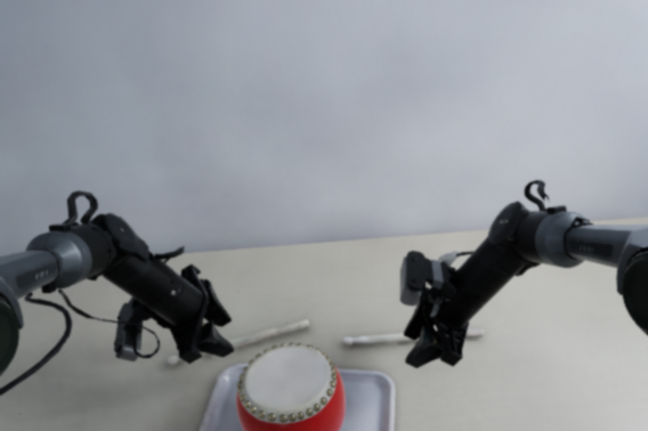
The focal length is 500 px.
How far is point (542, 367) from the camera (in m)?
0.768
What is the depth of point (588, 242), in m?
0.449
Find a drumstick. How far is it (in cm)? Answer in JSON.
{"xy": [379, 341], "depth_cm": 79.6}
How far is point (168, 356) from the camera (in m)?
0.790
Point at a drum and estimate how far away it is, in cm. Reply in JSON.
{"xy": [274, 420], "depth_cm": 58.0}
